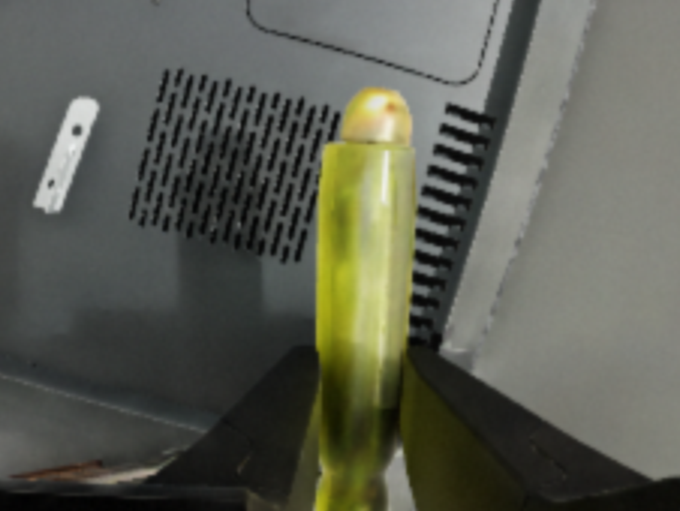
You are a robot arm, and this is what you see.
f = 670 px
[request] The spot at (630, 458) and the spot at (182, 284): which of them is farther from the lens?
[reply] the spot at (630, 458)
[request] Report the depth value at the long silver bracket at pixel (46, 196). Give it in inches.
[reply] around 5.4 inches
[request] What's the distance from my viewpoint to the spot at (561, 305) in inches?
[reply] around 7.6 inches
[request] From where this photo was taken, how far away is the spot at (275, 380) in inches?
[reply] around 3.6 inches
